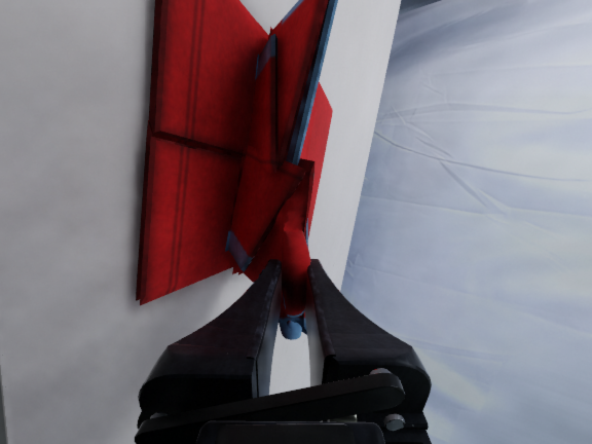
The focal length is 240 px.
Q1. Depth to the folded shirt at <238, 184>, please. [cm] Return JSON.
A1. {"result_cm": 16.2}

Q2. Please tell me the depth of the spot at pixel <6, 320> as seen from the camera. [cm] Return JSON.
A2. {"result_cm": 8.6}

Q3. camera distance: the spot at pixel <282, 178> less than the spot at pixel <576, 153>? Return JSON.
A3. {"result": true}

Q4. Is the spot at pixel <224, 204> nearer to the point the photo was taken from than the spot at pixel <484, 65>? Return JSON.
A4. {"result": true}

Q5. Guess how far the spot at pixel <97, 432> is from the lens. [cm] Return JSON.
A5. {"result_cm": 12.5}

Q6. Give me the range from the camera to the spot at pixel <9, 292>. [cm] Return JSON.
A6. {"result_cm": 8.5}

